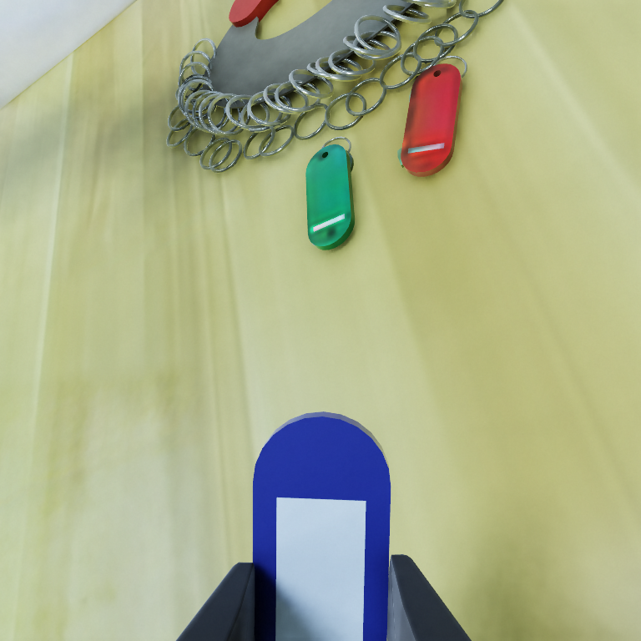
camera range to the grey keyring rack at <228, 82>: 38.3 cm
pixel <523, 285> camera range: 22.6 cm
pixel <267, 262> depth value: 30.4 cm
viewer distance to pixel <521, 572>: 18.7 cm
